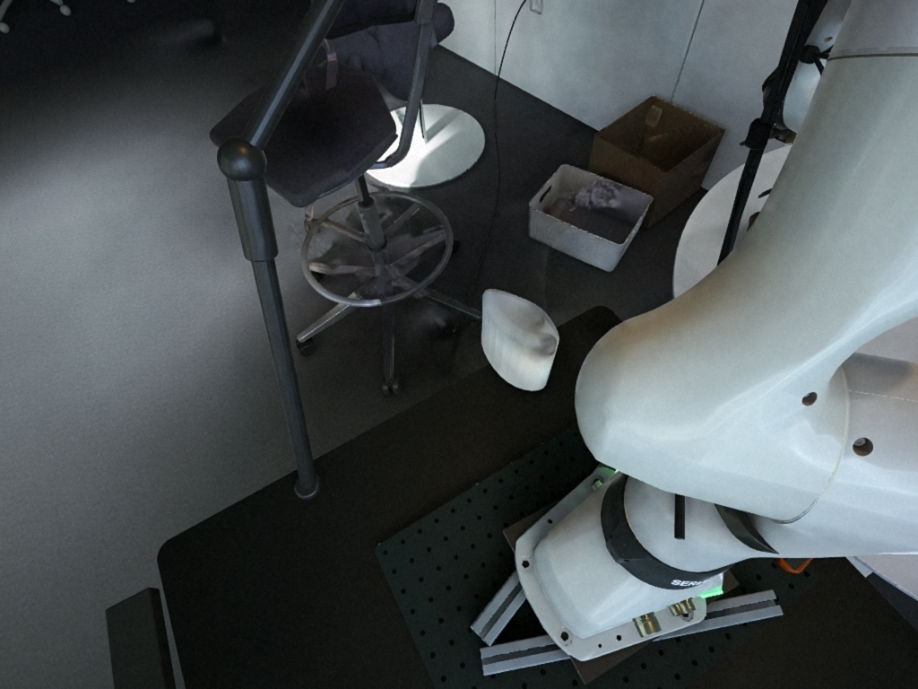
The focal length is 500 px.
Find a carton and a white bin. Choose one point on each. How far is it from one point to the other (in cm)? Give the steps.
Carton: pixel (654, 148), depth ≈ 215.3 cm
White bin: pixel (578, 223), depth ≈ 202.7 cm
Gap in the image plane ≈ 50.8 cm
Depth gap = 215.3 - 202.7 = 12.6 cm
Distance = sqrt(gap in the image plane^2 + depth gap^2) = sqrt(50.8^2 + 12.6^2) = 52.3 cm
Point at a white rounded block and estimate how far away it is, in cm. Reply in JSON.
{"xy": [513, 353], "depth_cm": 68.0}
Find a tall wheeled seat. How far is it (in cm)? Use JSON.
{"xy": [347, 135], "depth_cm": 130.1}
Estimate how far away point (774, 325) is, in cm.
23.6
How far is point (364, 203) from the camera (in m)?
1.411
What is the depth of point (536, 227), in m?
1.926
